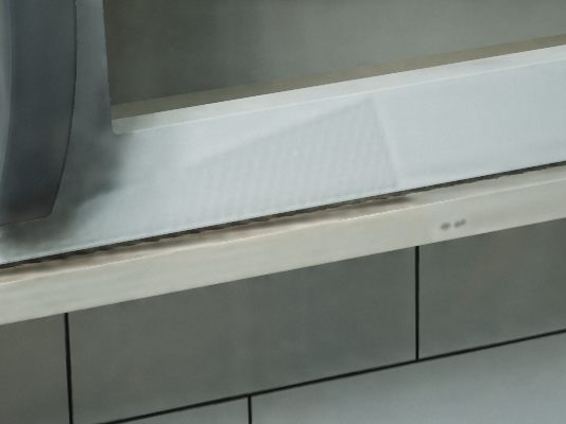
[request] distance from camera to the surface at (18, 195)?
[a] 0.472 metres [b] 0.799 metres
[reply] a
[request] Identify whichever of the surface at (512, 225) and the surface at (279, 357) lies farther from the camera.
[a] the surface at (512, 225) [b] the surface at (279, 357)
[reply] b
[request] Would the surface at (152, 223) be more than 1 metre from the camera in this shot?
[a] No [b] Yes
[reply] a
